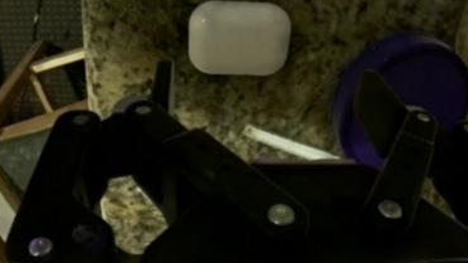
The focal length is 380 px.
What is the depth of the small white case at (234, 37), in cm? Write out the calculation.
Actual size ≈ 5.9 cm
Endpoints: (188, 36), (289, 39)
Size in the image = √((289 - 188)² + (39 - 36)²) = 101 px
Distance from the camera = focal length · actual size / size in the image = 380 · 5.9 / 101 = 22.2 cm
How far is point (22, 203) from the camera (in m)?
0.08
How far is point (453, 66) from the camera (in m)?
0.22
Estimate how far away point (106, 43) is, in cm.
23.6
